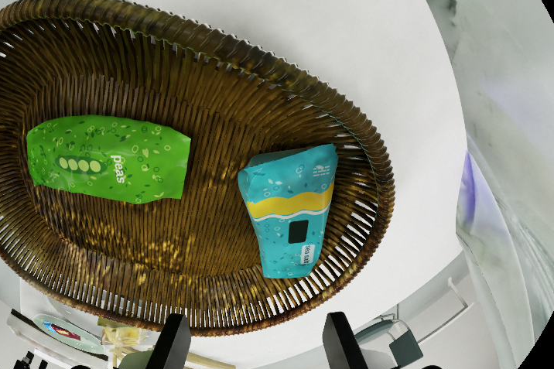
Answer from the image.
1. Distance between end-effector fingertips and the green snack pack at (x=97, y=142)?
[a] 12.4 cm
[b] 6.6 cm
[a]
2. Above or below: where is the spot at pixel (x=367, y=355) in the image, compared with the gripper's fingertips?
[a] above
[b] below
[b]
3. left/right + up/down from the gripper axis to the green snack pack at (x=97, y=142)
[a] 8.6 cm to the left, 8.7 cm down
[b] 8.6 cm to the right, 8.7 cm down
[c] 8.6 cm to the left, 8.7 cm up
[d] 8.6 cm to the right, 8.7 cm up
[c]
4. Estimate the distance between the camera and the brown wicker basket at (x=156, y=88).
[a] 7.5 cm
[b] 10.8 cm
[b]
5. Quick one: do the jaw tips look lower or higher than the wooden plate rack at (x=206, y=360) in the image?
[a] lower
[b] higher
[b]
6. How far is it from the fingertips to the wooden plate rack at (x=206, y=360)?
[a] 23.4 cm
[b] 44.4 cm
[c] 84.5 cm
[b]
